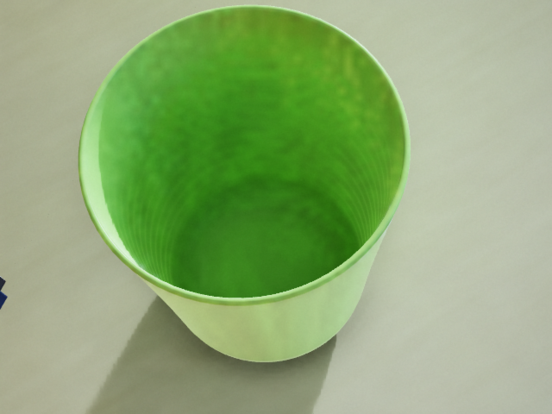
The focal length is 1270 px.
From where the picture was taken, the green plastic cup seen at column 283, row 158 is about 36.3 cm away.
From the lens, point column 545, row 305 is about 36.4 cm away.
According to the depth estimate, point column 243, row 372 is 36.2 cm from the camera.
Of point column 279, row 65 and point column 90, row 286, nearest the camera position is point column 279, row 65.
